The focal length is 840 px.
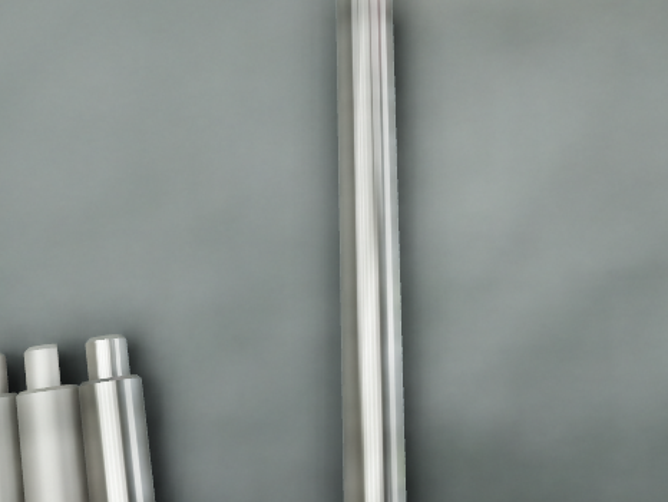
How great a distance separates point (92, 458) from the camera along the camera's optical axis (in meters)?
0.10

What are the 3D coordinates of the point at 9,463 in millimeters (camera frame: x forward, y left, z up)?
(105, 41, -27)

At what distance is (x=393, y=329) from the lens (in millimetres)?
107

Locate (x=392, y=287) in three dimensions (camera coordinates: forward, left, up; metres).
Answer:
(0.108, -0.008, -0.005)

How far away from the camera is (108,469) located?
104 millimetres

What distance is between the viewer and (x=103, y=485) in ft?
0.34

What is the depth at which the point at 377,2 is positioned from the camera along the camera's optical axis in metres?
0.11

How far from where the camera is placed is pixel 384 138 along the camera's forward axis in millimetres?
111

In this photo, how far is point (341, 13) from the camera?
0.12 meters

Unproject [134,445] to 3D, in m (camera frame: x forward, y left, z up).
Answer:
(0.105, 0.025, -0.024)

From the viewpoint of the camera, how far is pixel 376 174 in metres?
0.11

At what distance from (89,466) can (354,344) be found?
0.04 metres

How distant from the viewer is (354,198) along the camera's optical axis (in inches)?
4.31
